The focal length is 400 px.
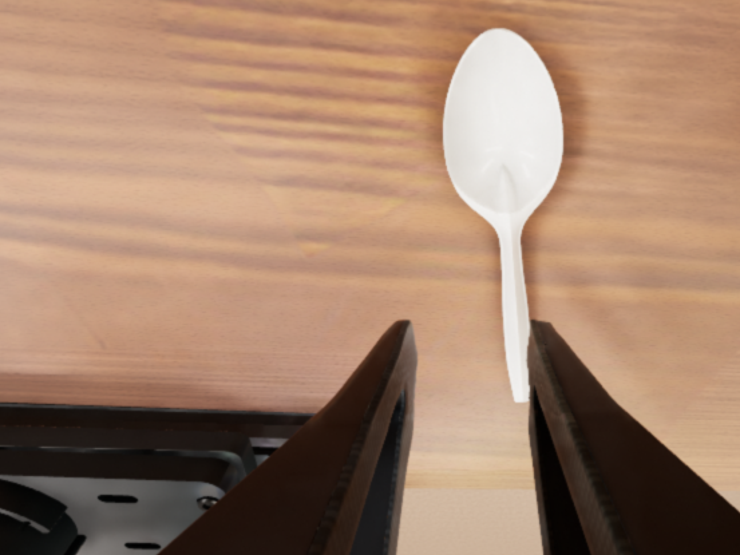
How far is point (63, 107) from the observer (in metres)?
0.147

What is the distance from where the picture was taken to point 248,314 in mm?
190

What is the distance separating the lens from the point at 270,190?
0.151 m

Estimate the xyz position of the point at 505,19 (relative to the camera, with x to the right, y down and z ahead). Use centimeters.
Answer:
(3.9, -7.4, 9.9)

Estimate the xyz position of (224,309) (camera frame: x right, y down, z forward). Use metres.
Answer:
(-0.053, 0.010, 0.190)

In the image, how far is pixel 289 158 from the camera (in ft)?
0.463

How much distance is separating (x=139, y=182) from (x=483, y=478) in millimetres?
221

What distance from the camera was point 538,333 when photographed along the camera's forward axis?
0.275 feet

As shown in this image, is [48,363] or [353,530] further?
[48,363]

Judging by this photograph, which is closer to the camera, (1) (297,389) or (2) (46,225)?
(2) (46,225)

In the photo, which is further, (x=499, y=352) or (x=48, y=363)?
(x=48, y=363)

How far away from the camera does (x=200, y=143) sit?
0.475ft

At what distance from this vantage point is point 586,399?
0.198 feet

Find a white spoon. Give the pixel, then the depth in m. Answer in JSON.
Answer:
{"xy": [510, 183], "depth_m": 0.124}

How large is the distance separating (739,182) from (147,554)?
308 millimetres

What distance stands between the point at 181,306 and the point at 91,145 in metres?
0.069

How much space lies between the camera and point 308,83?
0.124m

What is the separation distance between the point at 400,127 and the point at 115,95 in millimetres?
88
